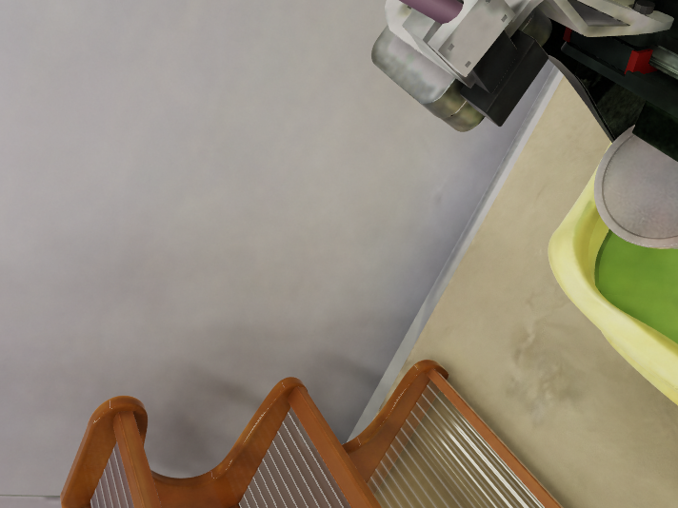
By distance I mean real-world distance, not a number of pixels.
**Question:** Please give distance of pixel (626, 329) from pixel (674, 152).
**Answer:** 169 millimetres.

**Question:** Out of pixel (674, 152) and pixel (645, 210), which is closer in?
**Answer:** Pixel (674, 152).

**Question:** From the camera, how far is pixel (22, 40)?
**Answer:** 428 millimetres.

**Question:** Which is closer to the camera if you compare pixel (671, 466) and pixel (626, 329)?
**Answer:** Pixel (626, 329).

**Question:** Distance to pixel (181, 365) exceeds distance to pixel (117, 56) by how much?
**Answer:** 142 millimetres.

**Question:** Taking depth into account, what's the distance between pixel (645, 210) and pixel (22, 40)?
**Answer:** 397 millimetres.

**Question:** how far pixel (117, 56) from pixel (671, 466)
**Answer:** 486 millimetres.

